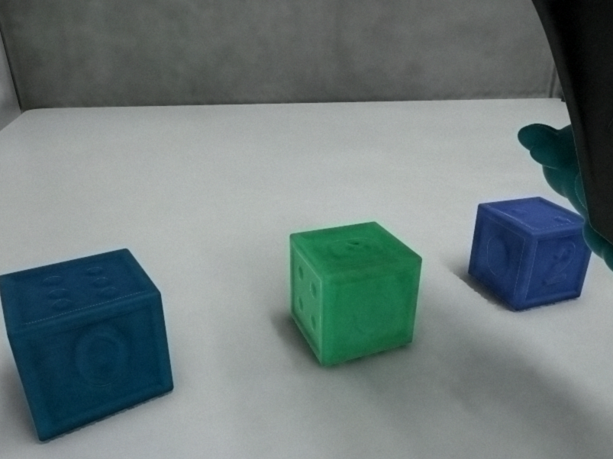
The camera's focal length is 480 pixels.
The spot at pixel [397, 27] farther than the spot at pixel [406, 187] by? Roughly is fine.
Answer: 0.52 meters
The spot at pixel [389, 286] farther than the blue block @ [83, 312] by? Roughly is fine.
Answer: 0.04 meters
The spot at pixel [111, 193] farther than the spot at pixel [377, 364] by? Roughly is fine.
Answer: 0.25 meters
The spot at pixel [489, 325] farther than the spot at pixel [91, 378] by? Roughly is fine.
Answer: 0.07 meters
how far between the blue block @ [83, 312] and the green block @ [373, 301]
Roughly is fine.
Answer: 0.13 meters
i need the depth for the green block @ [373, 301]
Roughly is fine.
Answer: 0.24 meters
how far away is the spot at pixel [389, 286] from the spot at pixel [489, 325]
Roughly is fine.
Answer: 0.08 meters
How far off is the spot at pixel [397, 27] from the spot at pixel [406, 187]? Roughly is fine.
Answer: 0.66 meters
